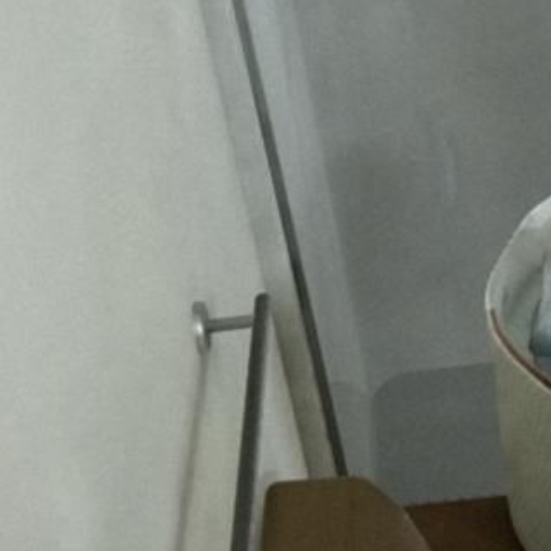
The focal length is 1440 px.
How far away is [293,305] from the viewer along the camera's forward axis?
1.903 meters

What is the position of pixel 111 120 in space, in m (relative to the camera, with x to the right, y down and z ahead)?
(-0.134, -0.127, 1.175)

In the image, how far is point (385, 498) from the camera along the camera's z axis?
158.4 cm

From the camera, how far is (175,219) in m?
1.380

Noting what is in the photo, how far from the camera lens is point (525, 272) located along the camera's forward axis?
1.636 metres

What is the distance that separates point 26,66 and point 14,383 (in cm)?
22.7

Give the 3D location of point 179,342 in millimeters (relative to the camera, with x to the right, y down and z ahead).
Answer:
(-88, 61, 1329)

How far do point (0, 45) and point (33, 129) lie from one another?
0.070 meters

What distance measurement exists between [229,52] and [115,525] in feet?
2.599

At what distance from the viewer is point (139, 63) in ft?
4.282

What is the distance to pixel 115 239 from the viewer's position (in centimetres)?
114.0

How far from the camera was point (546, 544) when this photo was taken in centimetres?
159.1

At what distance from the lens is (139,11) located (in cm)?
133.2

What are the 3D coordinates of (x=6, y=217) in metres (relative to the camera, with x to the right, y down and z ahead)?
(-0.165, -0.036, 0.881)

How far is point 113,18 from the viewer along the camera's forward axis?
122.5 cm

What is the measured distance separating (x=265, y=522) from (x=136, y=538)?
0.471 meters

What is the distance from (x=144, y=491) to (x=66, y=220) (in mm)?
246
